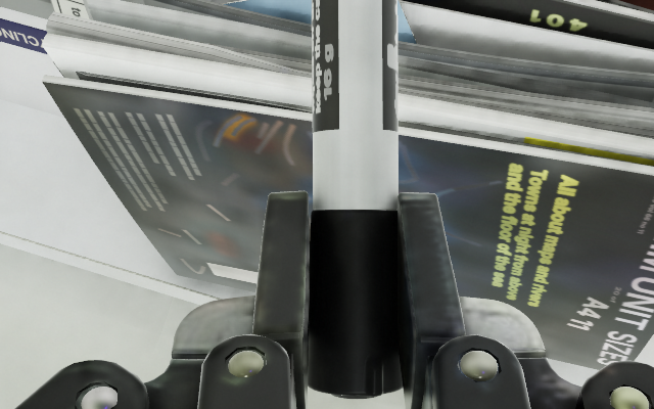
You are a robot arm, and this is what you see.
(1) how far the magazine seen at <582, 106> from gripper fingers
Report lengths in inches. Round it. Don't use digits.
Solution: seven inches
